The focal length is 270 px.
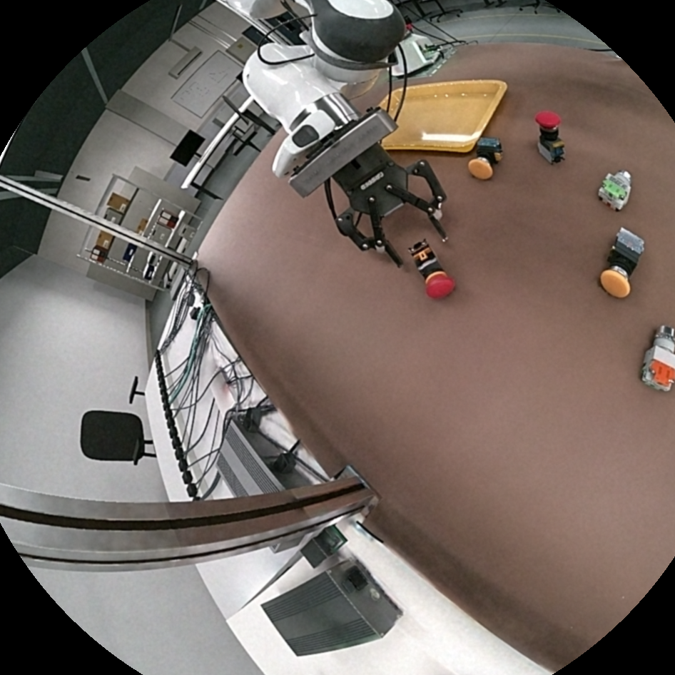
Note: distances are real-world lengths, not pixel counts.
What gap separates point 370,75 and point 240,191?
0.936 meters

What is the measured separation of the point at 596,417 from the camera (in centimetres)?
17.9

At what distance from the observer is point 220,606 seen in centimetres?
45.6

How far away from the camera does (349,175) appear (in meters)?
0.269

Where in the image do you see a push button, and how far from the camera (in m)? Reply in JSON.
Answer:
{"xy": [653, 359], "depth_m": 0.131}

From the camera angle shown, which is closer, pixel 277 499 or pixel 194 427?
pixel 277 499

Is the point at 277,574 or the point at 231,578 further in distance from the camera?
the point at 231,578

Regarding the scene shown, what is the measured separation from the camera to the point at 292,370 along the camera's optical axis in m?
0.474

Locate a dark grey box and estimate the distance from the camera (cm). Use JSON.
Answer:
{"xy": [320, 615], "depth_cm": 23.8}

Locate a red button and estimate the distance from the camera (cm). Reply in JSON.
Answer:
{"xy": [434, 280], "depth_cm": 31.2}

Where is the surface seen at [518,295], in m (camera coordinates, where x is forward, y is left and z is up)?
(0.270, -0.215, 0.051)

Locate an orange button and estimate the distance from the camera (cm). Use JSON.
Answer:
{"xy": [620, 264], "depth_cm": 16.6}

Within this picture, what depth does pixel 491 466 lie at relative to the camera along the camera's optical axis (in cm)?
24.1

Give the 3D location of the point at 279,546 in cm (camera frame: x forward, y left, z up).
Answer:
(32.1, 9.2, -31.7)

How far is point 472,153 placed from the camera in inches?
13.83

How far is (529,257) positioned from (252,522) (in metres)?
0.408

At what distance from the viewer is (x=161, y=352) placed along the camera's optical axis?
1013mm

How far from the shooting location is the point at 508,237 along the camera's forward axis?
29.1cm

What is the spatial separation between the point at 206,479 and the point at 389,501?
0.541 metres

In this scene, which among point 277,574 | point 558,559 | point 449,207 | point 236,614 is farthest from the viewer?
point 236,614

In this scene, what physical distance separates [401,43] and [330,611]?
1.249 metres
